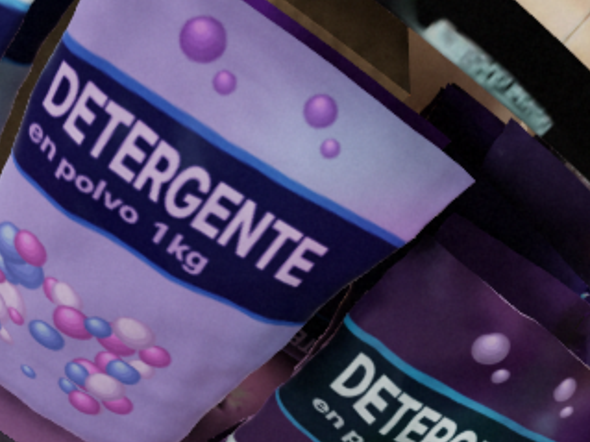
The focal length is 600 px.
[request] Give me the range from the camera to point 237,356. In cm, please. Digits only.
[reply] 31.1
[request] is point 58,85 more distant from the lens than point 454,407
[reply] no
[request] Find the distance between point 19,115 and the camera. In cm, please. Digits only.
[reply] 40.5
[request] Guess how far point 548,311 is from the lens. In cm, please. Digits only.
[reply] 35.5
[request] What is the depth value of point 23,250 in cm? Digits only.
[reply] 29.3
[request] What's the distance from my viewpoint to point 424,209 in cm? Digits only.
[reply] 26.9
